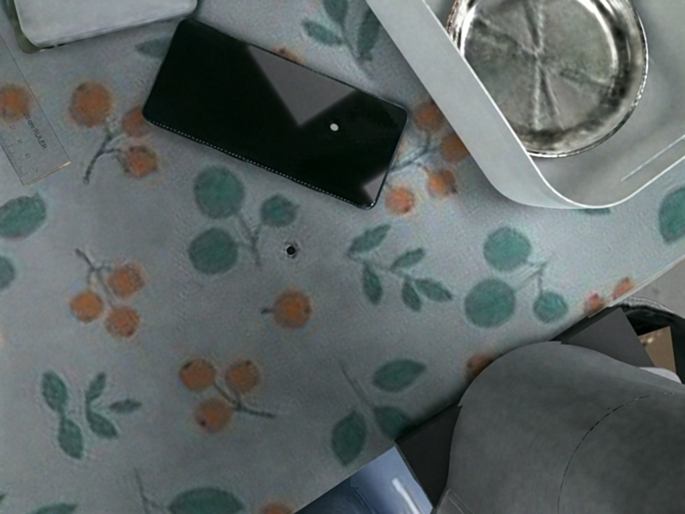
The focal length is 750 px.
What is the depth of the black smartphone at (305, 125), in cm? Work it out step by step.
Physical size ≈ 16.0 cm
Edges: (159, 66), (392, 161)
Size in the image = √((392 - 159)² + (161 - 66)²) = 252 px
Depth = focal length · physical size / size in the image = 750 · 16.0 / 252 = 47.6 cm
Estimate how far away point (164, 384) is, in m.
0.469
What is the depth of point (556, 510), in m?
0.339
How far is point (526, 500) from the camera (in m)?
0.375
